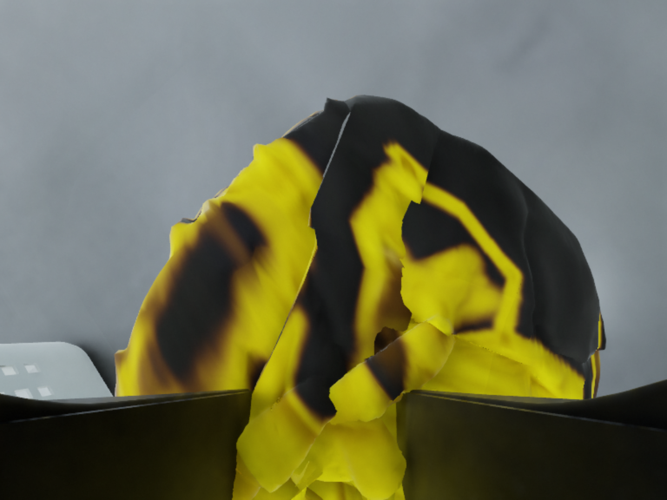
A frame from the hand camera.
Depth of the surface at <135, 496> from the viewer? Around 41 mm.
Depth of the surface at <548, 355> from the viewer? Around 104 mm.
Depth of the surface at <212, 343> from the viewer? Around 96 mm.
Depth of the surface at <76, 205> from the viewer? Around 375 mm.
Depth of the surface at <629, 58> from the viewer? Around 307 mm.
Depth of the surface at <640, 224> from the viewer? Around 294 mm.
